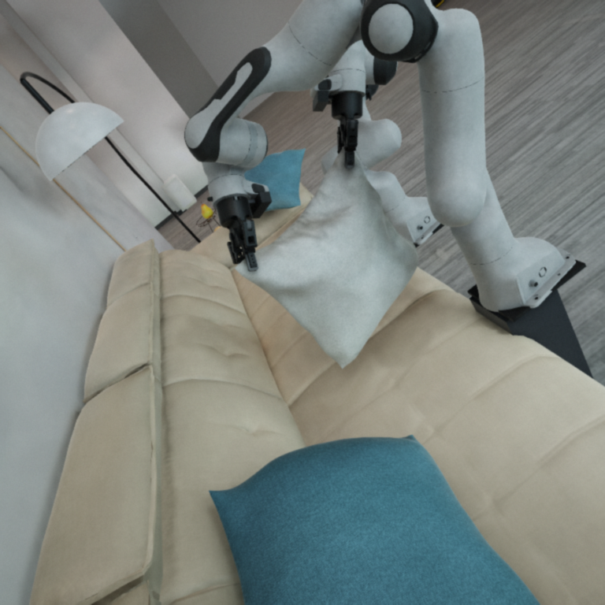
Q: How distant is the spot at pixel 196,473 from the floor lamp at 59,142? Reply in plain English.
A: The actual distance between the floor lamp at 59,142 and the spot at pixel 196,473 is close to 1.361 metres.
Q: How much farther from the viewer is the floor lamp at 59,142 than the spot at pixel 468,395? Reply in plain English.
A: Relative to the camera, the floor lamp at 59,142 is deeper than the spot at pixel 468,395 by 0.672 metres.
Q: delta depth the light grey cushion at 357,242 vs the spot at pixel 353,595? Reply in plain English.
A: The depth of the light grey cushion at 357,242 minus the depth of the spot at pixel 353,595 comes out to 0.479 metres.
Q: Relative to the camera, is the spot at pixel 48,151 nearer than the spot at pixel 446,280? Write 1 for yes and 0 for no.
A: 1
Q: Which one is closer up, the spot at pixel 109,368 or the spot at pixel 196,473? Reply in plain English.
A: Checking the spot at pixel 109,368 against the spot at pixel 196,473, the one with less depth is the spot at pixel 196,473.
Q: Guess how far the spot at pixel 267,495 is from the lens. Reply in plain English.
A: Looking through the camera, the spot at pixel 267,495 is about 0.729 metres away.
